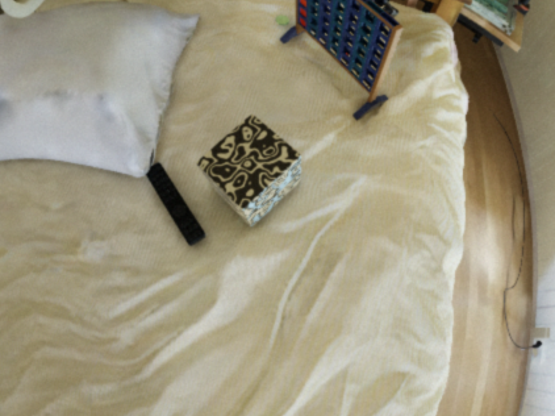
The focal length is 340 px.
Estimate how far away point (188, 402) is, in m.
0.512
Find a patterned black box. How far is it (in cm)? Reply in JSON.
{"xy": [242, 157], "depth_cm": 52.7}
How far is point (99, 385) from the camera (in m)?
0.499
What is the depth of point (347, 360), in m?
0.496
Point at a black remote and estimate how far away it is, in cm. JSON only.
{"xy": [196, 233], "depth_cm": 58.3}
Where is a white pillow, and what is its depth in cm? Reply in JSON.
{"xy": [101, 57], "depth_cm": 55.6}
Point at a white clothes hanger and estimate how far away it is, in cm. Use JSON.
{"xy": [33, 5], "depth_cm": 16.5}
